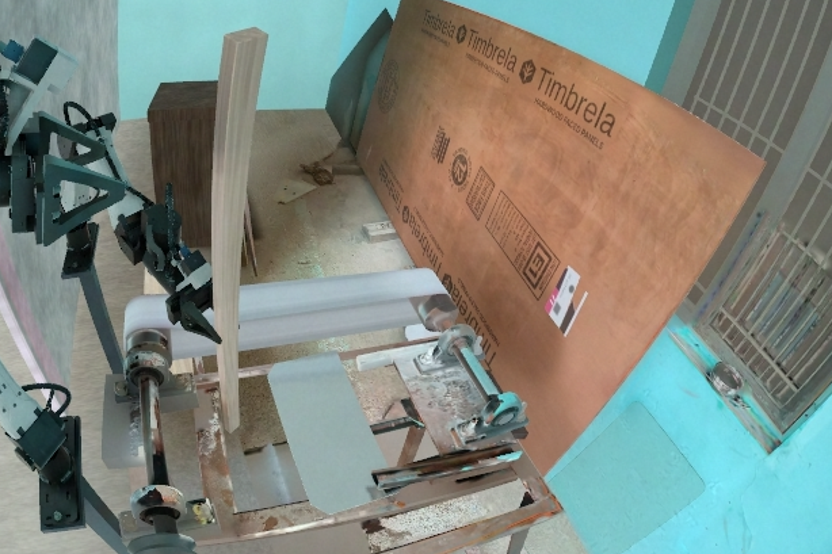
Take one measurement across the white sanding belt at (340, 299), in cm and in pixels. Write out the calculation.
Actual span ~ 14.0 cm
Opposite edges: (337, 276), (346, 335)
Span in pixels = sqrt((346 - 337)**2 + (335 - 276)**2) = 60 px
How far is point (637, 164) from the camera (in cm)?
118.6
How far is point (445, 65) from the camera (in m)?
2.118
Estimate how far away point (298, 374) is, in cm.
98.9
